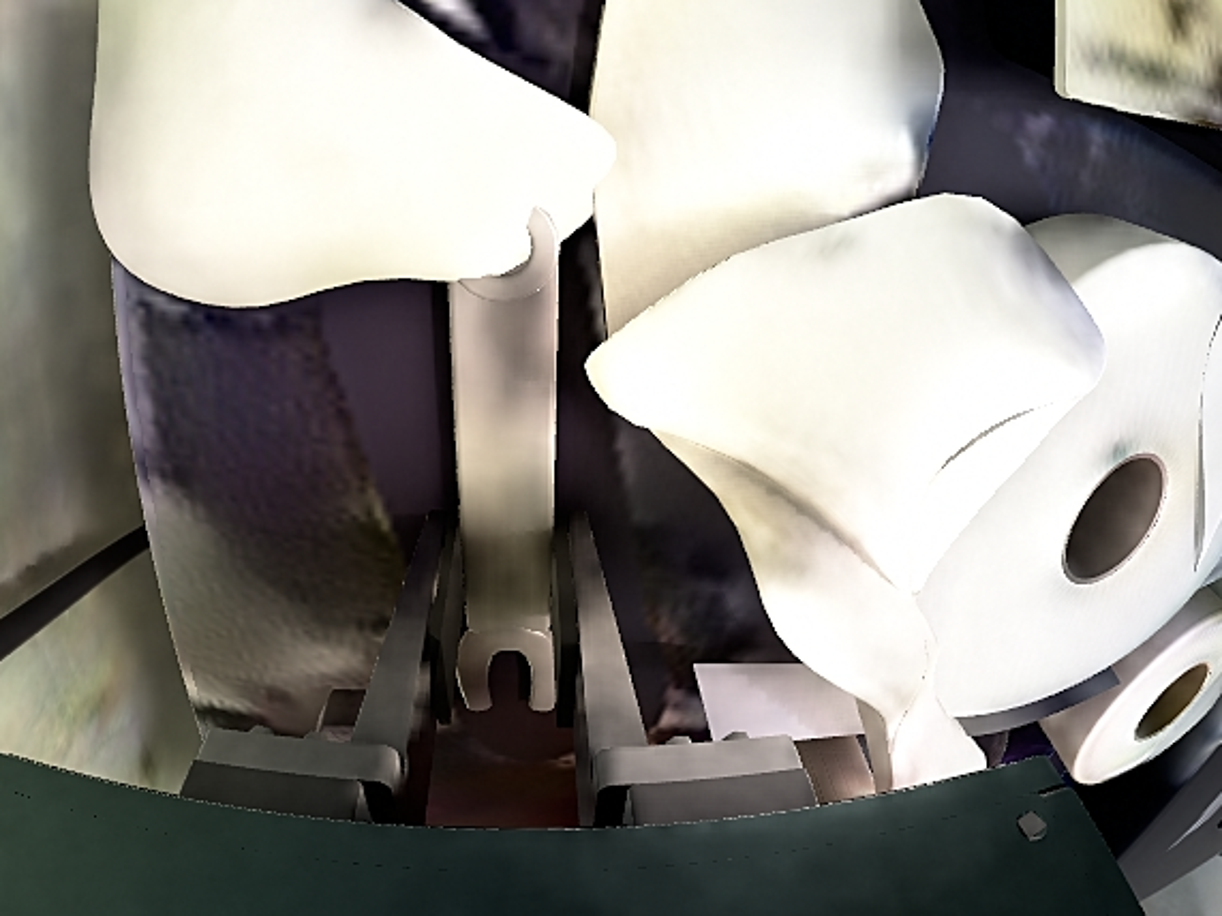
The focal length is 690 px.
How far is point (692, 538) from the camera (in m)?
0.150
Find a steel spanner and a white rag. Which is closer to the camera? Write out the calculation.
Steel spanner: pixel (518, 589), depth ≈ 14.9 cm
White rag: pixel (386, 146), depth ≈ 10.4 cm
Compare the depths: 10.4 < 14.9
Closer: white rag
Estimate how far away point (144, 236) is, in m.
0.110
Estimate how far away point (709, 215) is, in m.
0.115
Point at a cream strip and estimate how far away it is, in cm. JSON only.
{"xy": [1128, 16], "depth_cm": 7.1}
